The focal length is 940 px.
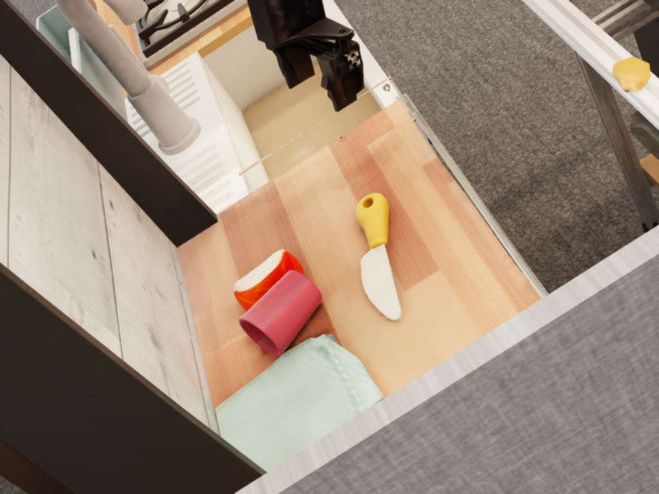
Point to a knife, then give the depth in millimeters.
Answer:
(381, 294), 685 millimeters

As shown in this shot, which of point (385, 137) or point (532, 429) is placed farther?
point (385, 137)

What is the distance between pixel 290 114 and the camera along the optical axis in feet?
3.637

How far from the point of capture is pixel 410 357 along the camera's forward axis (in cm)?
63.8

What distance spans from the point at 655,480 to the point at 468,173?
1.127m

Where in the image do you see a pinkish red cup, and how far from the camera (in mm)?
(277, 333), 678 mm

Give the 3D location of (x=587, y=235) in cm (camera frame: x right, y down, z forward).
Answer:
(36.9, -1.6, 133.6)

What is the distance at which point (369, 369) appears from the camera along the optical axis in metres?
0.650

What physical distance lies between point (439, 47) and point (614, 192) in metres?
0.591

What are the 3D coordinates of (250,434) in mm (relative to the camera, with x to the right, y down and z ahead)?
(-56, 132, 656)

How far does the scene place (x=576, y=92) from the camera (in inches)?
60.87

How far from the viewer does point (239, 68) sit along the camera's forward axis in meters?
1.134

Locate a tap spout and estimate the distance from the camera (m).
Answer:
(101, 36), 0.888 m

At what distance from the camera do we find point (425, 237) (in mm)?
709

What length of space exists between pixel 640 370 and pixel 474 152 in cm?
120.8

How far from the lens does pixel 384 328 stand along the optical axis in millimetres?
668

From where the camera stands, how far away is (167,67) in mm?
1115

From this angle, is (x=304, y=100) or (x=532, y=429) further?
(x=304, y=100)

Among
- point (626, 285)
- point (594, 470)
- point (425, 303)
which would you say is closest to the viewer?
point (626, 285)

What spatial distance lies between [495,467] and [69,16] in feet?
2.114
